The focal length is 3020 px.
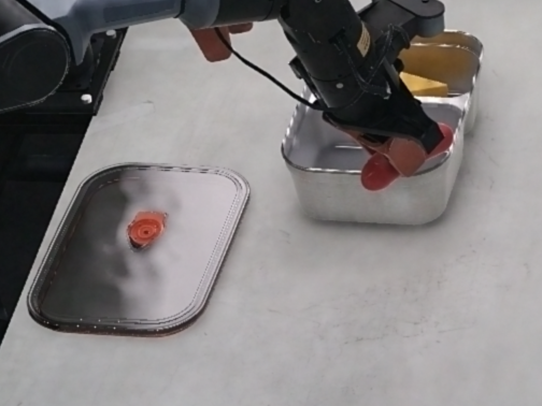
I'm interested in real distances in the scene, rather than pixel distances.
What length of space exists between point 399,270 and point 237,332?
0.149 m

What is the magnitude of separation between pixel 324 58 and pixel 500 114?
1.173 ft

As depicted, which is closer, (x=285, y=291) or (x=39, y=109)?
(x=285, y=291)

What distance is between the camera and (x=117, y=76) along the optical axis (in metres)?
2.791

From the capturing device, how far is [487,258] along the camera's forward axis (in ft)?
8.227

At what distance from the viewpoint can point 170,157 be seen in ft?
8.786

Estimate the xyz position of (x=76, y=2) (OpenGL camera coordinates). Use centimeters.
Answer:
(-14.1, 14.5, -219.1)

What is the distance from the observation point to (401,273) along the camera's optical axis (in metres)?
2.506

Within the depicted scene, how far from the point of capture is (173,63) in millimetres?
2796

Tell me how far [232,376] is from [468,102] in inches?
13.24

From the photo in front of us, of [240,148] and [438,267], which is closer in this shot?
[438,267]

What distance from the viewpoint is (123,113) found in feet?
8.996

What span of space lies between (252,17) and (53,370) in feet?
1.196

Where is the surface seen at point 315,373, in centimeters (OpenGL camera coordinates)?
(3.6, -13.6, -241.6)

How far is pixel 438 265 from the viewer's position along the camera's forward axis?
2.508 m

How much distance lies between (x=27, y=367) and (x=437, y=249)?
35.6 cm

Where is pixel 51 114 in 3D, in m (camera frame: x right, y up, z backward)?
(-0.200, 0.081, -2.751)

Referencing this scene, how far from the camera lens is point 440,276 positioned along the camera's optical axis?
249.6 cm

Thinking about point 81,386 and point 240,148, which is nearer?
point 81,386

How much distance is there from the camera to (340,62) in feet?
7.735

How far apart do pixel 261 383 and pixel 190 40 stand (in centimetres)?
51.1
